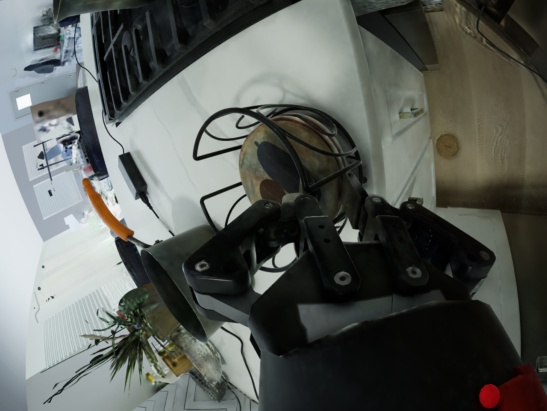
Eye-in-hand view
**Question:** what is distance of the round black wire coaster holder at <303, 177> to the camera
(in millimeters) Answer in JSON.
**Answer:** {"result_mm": 128}

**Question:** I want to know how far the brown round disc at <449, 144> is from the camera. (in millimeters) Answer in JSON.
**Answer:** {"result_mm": 805}

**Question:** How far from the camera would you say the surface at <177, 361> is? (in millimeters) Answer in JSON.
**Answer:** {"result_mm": 663}

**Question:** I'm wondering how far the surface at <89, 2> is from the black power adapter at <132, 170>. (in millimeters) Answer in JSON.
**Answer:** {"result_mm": 408}

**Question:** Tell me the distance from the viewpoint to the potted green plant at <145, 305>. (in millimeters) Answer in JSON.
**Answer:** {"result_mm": 614}

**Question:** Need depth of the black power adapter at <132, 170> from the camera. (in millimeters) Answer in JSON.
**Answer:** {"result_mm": 507}

